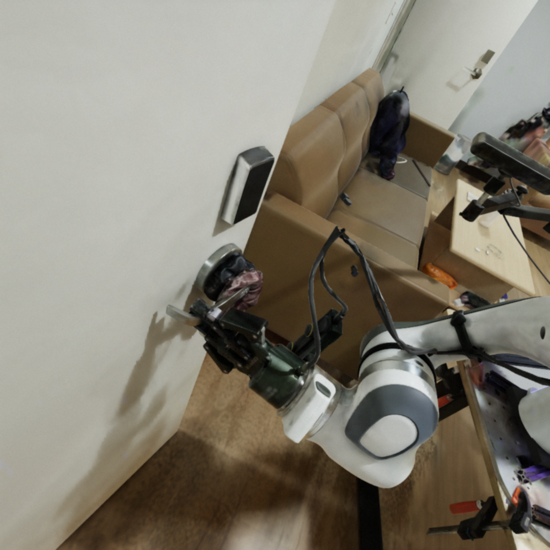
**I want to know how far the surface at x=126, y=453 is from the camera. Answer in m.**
The surface at x=126, y=453 sits about 0.87 m away.

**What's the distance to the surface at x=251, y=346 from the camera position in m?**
It's roughly 0.45 m from the lens.

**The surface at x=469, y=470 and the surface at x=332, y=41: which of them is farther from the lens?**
My answer is the surface at x=469, y=470.

